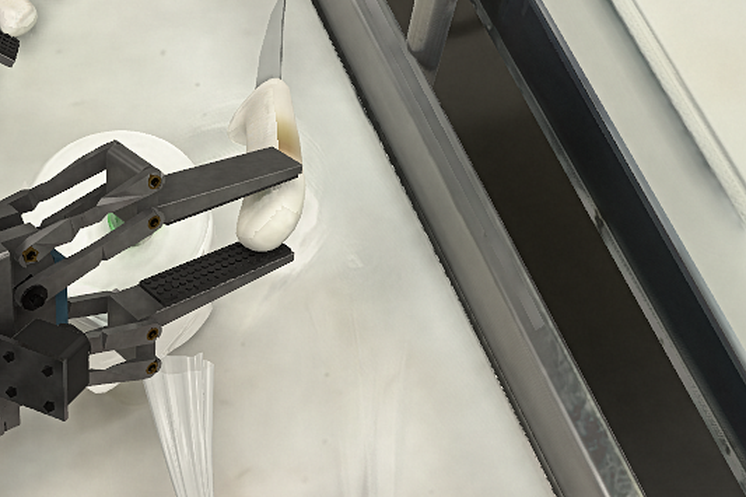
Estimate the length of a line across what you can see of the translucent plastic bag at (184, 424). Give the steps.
Actual size ≈ 3.1 cm
Opposite edges: (155, 424), (212, 424)
Size in the image = 212 - 155 = 57 px
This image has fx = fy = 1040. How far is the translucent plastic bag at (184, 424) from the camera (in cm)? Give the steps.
Depth = focal length * actual size / size in the image = 1040 * 3.1 / 57 = 56.6 cm
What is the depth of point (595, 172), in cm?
83.1
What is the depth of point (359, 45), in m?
0.84
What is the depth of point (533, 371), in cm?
71.6
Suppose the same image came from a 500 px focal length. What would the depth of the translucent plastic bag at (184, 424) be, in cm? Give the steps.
Depth = focal length * actual size / size in the image = 500 * 3.1 / 57 = 27.2 cm
